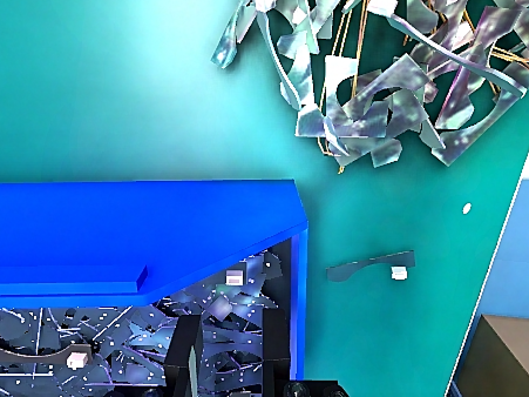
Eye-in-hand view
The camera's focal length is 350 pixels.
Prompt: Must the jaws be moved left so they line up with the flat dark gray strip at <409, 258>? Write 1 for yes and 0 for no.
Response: 0

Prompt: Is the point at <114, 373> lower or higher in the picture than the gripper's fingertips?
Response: lower

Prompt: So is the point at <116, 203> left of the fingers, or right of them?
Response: left

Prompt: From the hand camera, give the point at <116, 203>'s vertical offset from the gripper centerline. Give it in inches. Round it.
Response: 1 in up

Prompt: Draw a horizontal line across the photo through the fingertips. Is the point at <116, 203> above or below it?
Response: above

